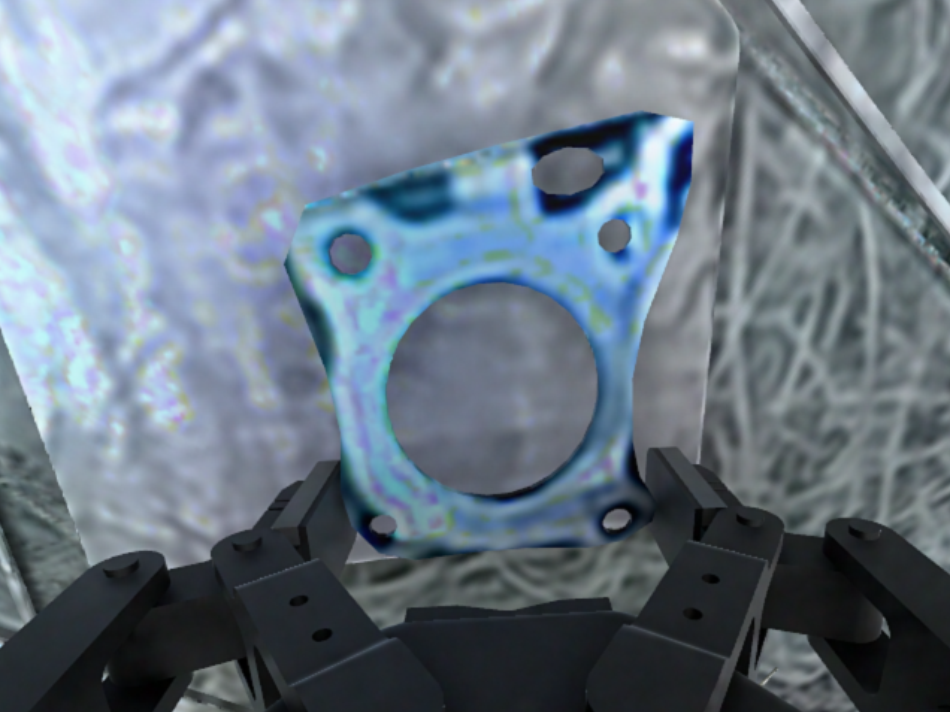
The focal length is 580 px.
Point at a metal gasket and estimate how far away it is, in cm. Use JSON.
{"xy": [408, 224], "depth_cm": 11.9}
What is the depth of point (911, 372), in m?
0.193
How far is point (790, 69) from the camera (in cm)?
16.4
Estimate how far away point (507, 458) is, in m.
0.172
